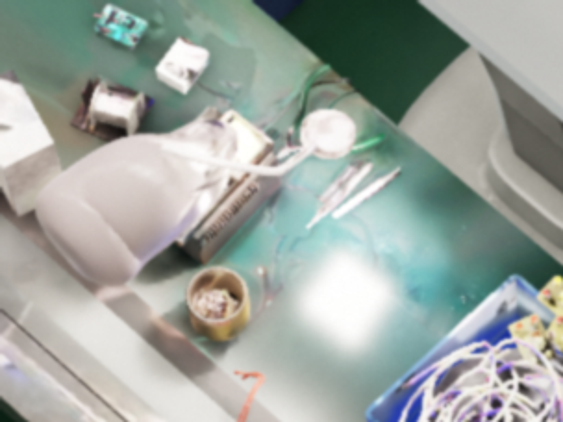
Input: What's the actual width across the yellow hollow cylinder? In m, please.
Output: 0.08
